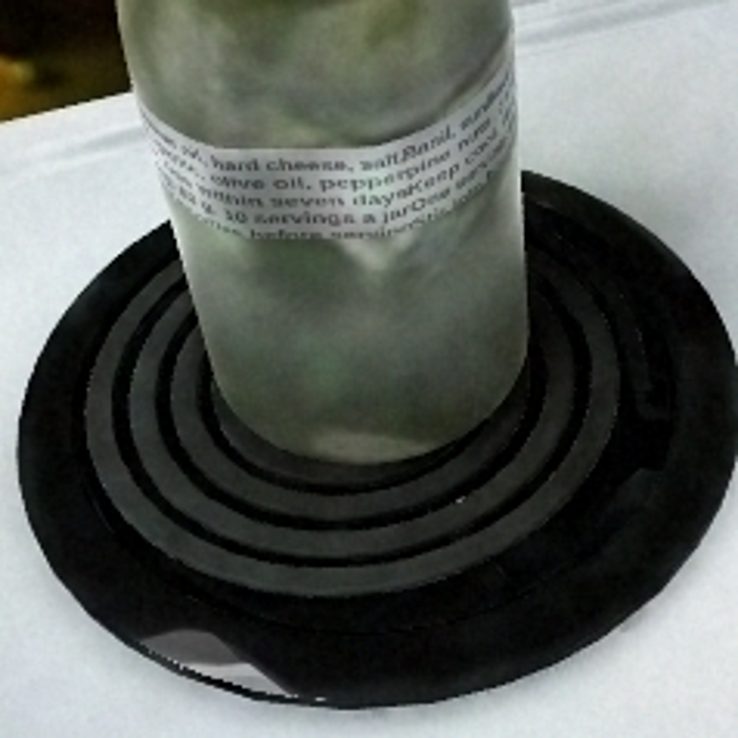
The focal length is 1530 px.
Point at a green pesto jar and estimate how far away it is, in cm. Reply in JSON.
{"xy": [373, 153], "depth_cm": 30.5}
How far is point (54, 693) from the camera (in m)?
0.36
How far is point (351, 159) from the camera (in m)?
0.31
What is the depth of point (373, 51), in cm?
29.1
